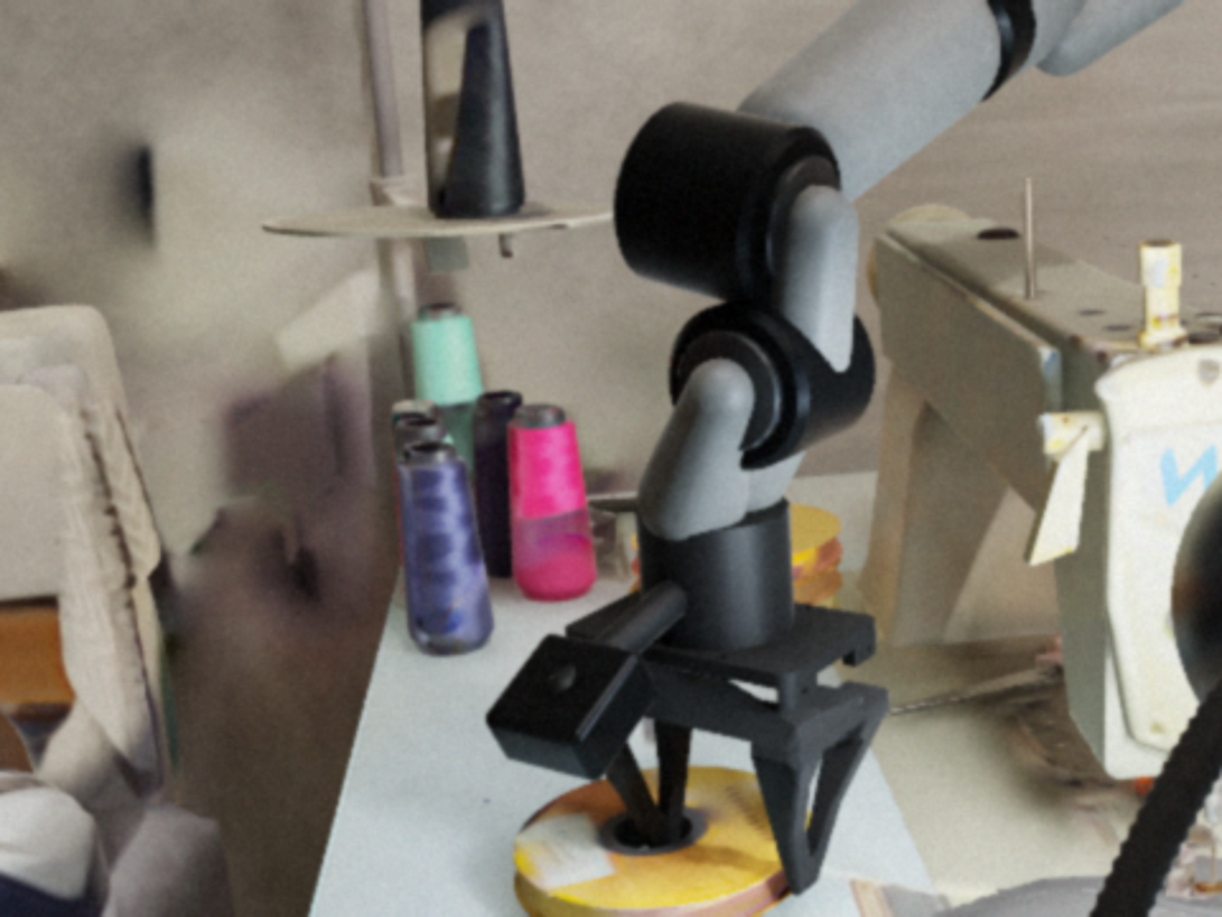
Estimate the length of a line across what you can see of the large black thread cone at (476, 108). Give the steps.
Actual size ≈ 4.7 cm
Edges: (423, 110), (516, 107)
Apparent size = √((516 − 423)² + (110 − 107)²) = 93 px
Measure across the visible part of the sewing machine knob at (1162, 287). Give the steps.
Actual size ≈ 3.8 cm
Edges: (1162, 239), (1162, 348)
Apparent size = 348 − 239 = 109 px
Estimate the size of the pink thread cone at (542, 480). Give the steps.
Actual size ≈ 11.8 cm
Edges: (533, 403), (558, 600)
Apparent size = √((558 − 533)² + (600 − 403)²) = 199 px
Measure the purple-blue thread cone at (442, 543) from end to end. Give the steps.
Actual size ≈ 12.0 cm
Edges: (432, 440), (454, 657)
Apparent size = √((454 − 432)² + (657 − 440)²) = 218 px
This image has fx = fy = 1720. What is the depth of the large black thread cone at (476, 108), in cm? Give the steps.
Depth = focal length × actual size / apparent size = 1720 × 4.7 / 93 = 86.9 cm
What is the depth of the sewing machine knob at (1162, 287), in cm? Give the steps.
Depth = focal length × actual size / apparent size = 1720 × 3.8 / 109 = 60.0 cm
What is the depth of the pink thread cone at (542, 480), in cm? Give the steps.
Depth = focal length × actual size / apparent size = 1720 × 11.8 / 199 = 102.0 cm
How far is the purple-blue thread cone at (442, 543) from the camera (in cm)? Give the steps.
Depth = focal length × actual size / apparent size = 1720 × 12.0 / 218 = 94.7 cm
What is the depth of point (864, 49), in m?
0.622
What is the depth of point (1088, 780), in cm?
74.6
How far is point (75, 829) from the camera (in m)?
1.047
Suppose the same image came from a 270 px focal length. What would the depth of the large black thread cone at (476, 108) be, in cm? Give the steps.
Depth = focal length × actual size / apparent size = 270 × 4.7 / 93 = 13.6 cm
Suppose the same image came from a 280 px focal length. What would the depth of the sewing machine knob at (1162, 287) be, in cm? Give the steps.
Depth = focal length × actual size / apparent size = 280 × 3.8 / 109 = 9.8 cm
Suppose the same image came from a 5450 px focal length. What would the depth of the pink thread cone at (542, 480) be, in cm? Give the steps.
Depth = focal length × actual size / apparent size = 5450 × 11.8 / 199 = 323.2 cm
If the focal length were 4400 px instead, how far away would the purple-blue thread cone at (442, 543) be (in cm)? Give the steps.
Depth = focal length × actual size / apparent size = 4400 × 12.0 / 218 = 242.2 cm
